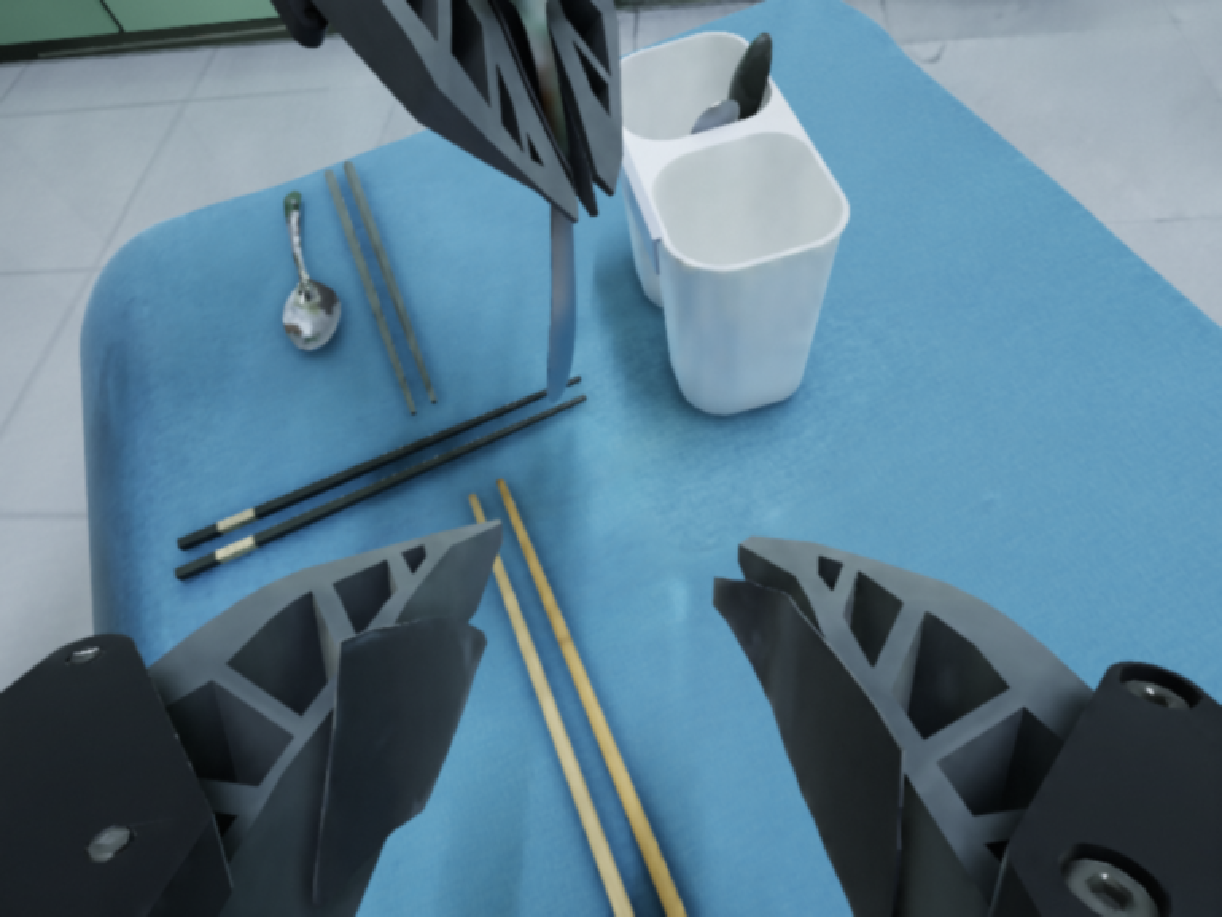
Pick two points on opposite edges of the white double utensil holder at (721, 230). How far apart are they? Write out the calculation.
Physical span ≈ 19.3 cm
Edges: (684, 38), (788, 396)
Span in pixels = √((788 − 684)² + (396 − 38)²) = 373 px
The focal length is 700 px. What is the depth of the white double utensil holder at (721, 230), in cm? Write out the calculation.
Distance = focal length × physical span ÷ span in pixels = 700 × 19.3 ÷ 373 = 36.2 cm
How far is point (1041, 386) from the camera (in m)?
0.379
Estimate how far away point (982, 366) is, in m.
0.389
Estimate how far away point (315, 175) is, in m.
0.544
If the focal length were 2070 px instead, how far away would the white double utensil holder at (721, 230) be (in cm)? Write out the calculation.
Distance = focal length × physical span ÷ span in pixels = 2070 × 19.3 ÷ 373 = 107.1 cm
